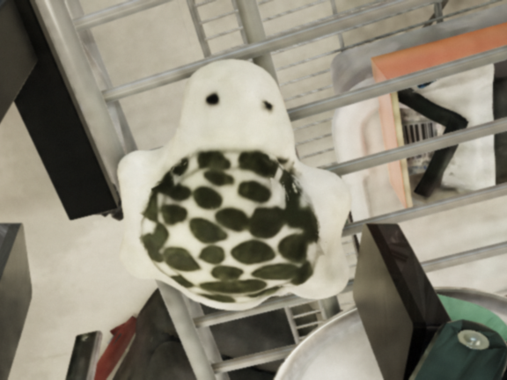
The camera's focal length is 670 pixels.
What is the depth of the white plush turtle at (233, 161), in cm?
17.4
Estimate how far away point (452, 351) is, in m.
0.112
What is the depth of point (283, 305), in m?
0.207
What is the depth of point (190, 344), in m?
0.209
